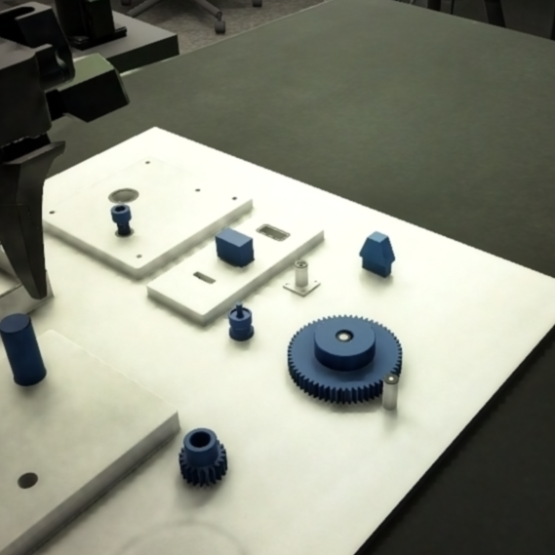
Question: delta depth the small blue bolt at [124, 218] vs the small blue stepped cylinder at [238, 330]?
Answer: 0.073 m

Question: distance from camera to the small blue block at [380, 251]?
Answer: 0.496 m

Question: Find the depth of the point at [93, 263].
Answer: 0.534 m

Question: Could you estimate how far the point at [402, 399] is from the camera?
Answer: 0.421 m

Question: Depth reading at the point at [281, 473]?
Answer: 0.385 m

